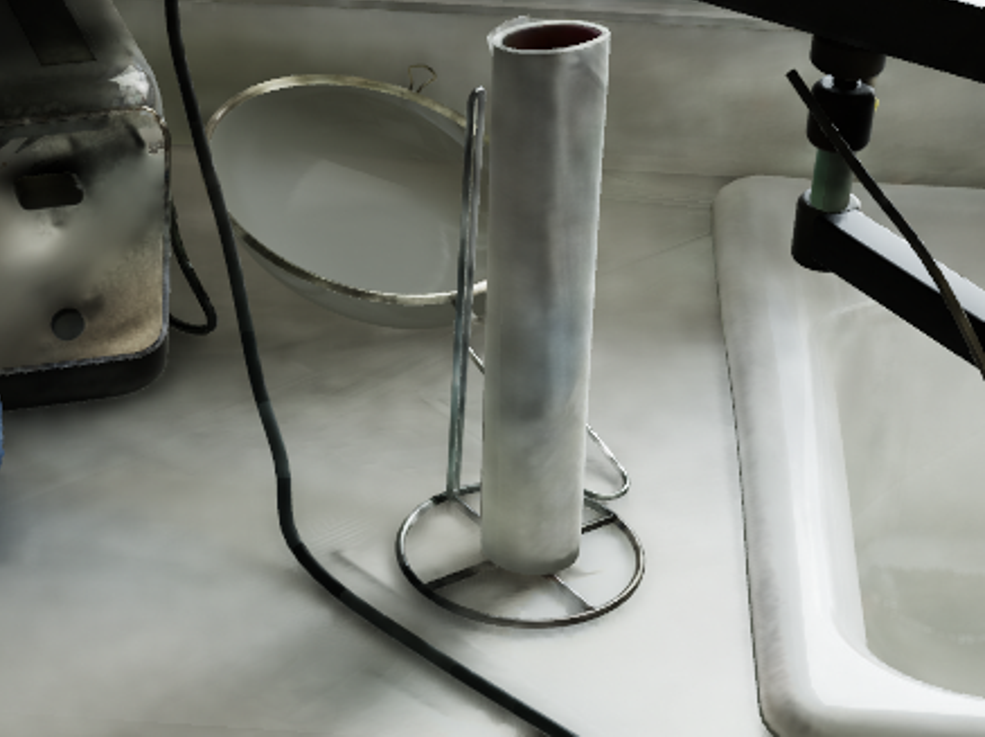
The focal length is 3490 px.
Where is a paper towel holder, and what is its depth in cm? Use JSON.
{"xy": [548, 55], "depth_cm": 160.2}
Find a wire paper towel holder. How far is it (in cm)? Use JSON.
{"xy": [469, 190], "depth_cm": 170.7}
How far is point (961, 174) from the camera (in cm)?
211.9
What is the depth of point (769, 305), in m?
1.951
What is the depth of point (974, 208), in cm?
206.7
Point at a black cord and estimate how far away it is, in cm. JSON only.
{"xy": [327, 582], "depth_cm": 172.3}
